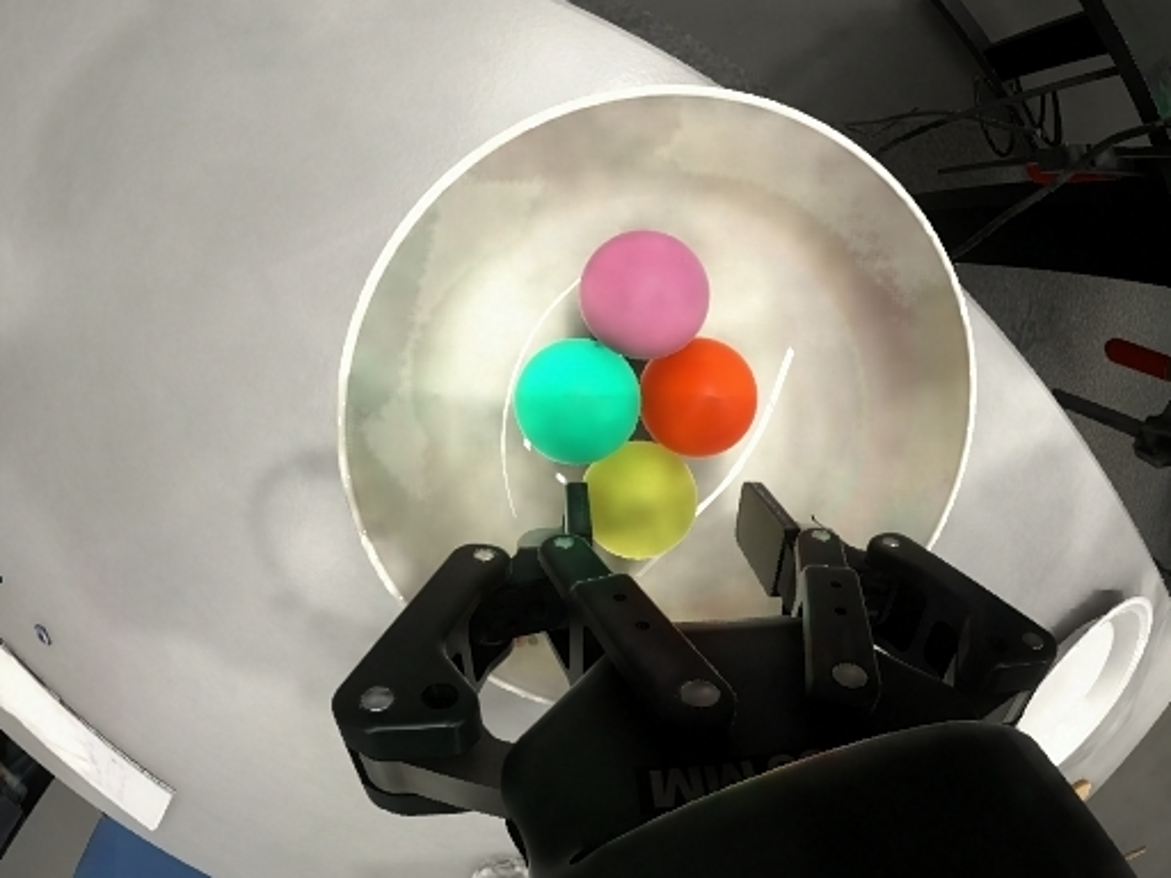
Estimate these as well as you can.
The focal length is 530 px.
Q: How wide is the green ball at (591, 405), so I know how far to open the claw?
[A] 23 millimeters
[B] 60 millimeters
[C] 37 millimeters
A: [C] 37 millimeters
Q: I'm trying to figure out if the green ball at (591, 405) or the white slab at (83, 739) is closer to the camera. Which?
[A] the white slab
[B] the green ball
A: [B] the green ball
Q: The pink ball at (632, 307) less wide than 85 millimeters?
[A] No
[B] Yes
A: [B] Yes
